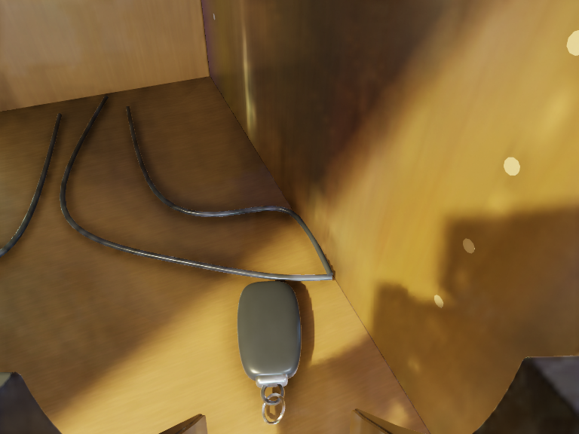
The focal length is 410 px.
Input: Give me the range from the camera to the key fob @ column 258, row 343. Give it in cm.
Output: 19.8 centimeters
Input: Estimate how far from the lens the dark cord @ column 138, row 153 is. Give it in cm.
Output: 31.3 centimeters
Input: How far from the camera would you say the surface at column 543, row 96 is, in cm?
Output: 9.2 centimeters
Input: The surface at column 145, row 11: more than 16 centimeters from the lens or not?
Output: Yep
